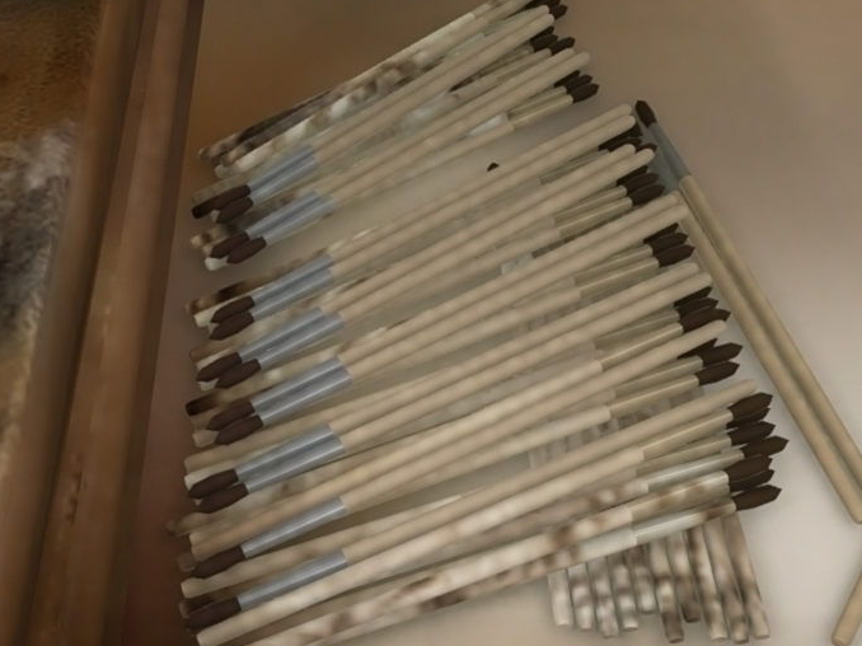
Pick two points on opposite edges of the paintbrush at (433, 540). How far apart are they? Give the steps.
Real size ~ 20.2 cm
Edges: (198, 642), (772, 395)
Size in the image = sqrt((772 - 198)**2 + (642 - 395)**2) = 625 px
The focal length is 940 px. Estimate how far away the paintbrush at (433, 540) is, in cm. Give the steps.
Depth = focal length * real size / size in the image = 940 * 20.2 / 625 = 30.4 cm
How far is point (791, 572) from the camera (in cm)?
29.7
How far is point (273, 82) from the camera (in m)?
0.437
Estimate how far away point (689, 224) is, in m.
0.376
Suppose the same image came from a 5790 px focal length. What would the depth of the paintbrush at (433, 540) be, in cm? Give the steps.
Depth = focal length * real size / size in the image = 5790 * 20.2 / 625 = 187.1 cm
